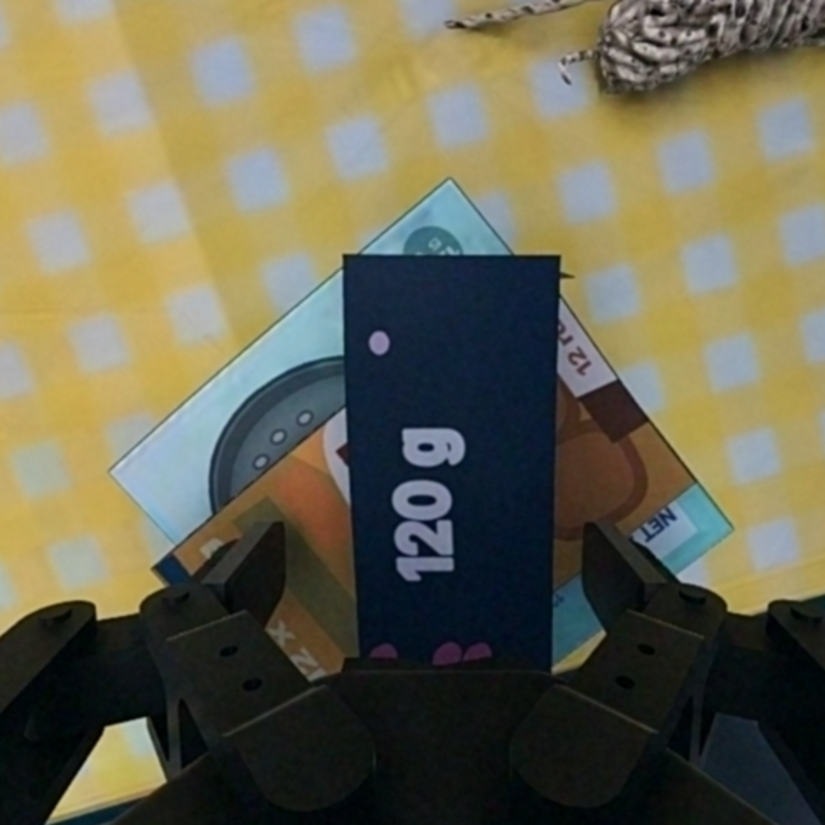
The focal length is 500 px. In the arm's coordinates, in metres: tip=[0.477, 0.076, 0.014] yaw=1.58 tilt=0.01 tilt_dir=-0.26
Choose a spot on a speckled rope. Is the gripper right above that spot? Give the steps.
Speckled rope: at (643, 27)
Going straight down, the gripper lands at: (434, 538)
Gap right in the image ≈ 0.090 m
Gap up in the image ≈ 0.193 m
Image right, in the arm's axes = (cos(yaw), sin(yaw)) = (cos(1.58), sin(1.58)) = (-0.009, 1.000)
Image up, in the arm's axes = (-sin(yaw), cos(yaw)) = (-1.000, -0.009)
Move = gap right × image right + gap up × image up = 0.090 × (-0.009, 1.000) + 0.193 × (-1.000, -0.009) = (-0.194, 0.088) m
New position = tip + move = (0.477, 0.076) + (-0.194, 0.088) = (0.283, 0.164) m
Distance to move = √((-0.194)² + 0.088²) = 0.213 m
Lined up (within 0.02 m)? 0.213 ≥ 0.02, so no
